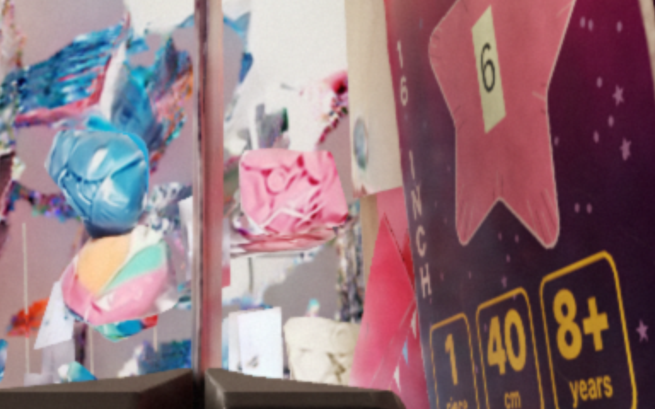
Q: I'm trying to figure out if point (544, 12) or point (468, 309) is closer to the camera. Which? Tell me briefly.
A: Point (544, 12).
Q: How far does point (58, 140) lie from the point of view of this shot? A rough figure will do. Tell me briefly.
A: Somewhere near 76 centimeters.
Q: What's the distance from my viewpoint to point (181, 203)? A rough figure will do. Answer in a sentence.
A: Point (181, 203) sits about 79 centimeters away.
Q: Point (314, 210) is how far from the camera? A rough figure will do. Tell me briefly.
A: 80 centimeters.
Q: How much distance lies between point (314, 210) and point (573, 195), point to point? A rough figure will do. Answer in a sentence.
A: The distance is about 57 centimeters.
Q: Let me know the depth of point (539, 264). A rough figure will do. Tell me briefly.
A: Close to 25 centimeters.
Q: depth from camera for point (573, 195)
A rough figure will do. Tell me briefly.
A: Roughly 23 centimeters.
